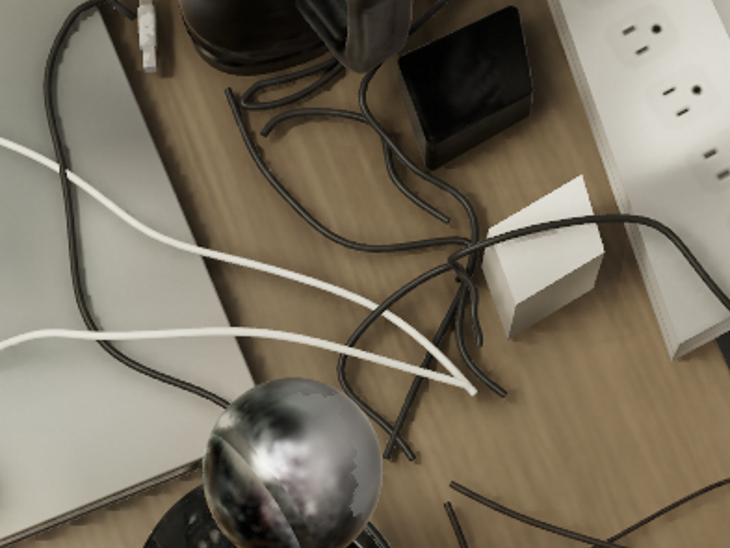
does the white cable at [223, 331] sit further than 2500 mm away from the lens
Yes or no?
No.
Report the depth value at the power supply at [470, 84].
Roughly 1121 mm.
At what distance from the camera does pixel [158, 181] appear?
About 1120 mm from the camera.
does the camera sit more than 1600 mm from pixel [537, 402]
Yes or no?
No.
